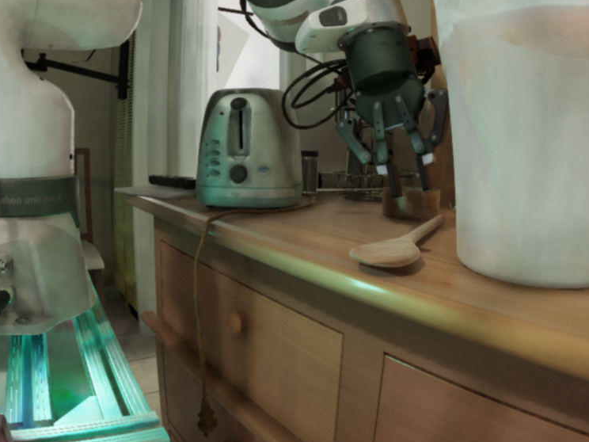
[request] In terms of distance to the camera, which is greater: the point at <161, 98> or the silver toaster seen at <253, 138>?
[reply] point at <161, 98>
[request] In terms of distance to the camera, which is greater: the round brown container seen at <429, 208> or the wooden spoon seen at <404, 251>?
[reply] round brown container
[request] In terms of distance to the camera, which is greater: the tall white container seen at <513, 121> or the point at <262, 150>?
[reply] point at <262, 150>
